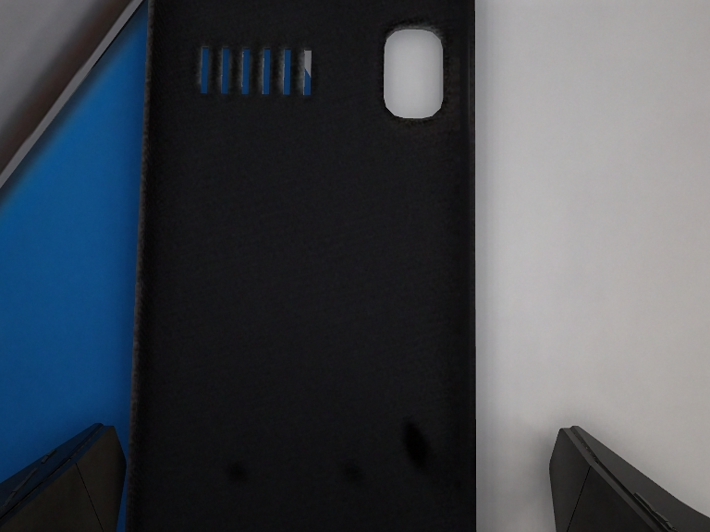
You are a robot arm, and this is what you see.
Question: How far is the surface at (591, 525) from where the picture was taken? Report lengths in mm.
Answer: 127mm

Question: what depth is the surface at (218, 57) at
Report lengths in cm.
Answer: 16.3cm

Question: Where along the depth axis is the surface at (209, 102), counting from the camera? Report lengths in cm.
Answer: 16.2cm

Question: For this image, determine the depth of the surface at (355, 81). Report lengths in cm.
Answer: 16.2cm

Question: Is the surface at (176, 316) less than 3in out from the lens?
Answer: No

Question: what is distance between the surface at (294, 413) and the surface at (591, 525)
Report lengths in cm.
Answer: 5.0cm

